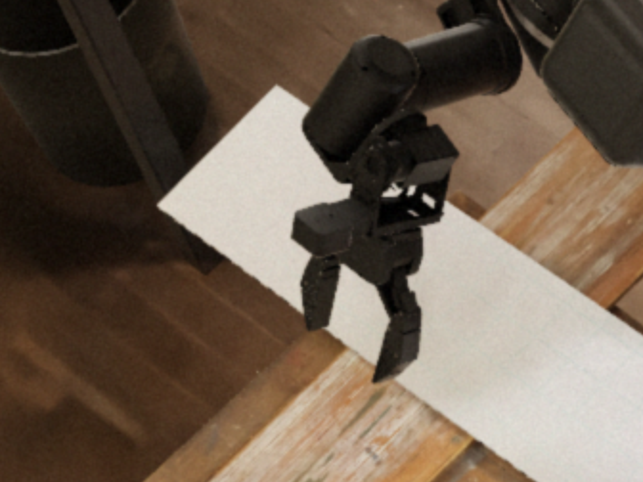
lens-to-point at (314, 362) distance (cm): 446
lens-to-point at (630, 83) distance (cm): 375
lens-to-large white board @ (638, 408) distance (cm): 431
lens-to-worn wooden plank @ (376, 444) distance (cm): 437
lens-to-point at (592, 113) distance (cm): 379
